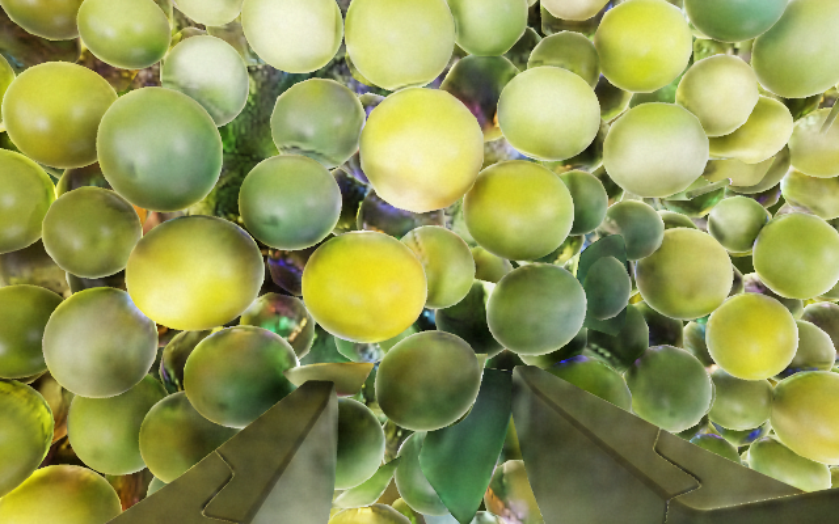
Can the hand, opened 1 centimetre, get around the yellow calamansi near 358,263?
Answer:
No.
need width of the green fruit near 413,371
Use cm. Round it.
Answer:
2 centimetres.
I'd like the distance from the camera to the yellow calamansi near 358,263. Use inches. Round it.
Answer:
4 inches.
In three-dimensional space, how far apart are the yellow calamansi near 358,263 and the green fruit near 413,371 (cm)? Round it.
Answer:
2 centimetres.
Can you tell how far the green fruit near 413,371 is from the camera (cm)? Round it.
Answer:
11 centimetres.
